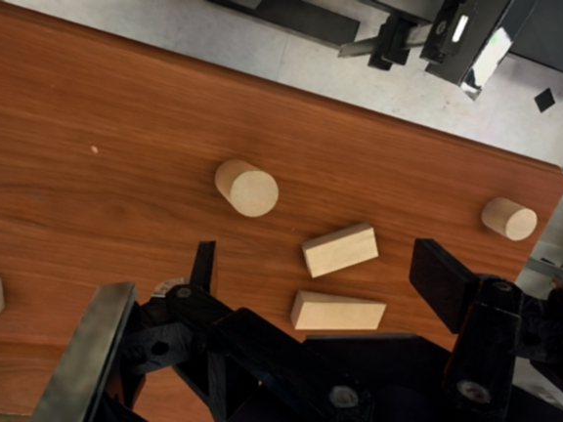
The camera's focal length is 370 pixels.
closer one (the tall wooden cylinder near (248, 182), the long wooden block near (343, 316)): The tall wooden cylinder.
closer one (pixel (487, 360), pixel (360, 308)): Pixel (487, 360).
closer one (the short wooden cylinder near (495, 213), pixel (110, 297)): Pixel (110, 297).
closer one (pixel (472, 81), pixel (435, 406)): Pixel (435, 406).
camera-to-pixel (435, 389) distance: 8.2 centimeters.
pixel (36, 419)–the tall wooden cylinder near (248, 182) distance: 17.9 centimeters.
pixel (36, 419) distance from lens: 6.3 centimeters.
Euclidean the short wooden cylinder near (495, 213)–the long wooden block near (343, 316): 16.0 centimeters.
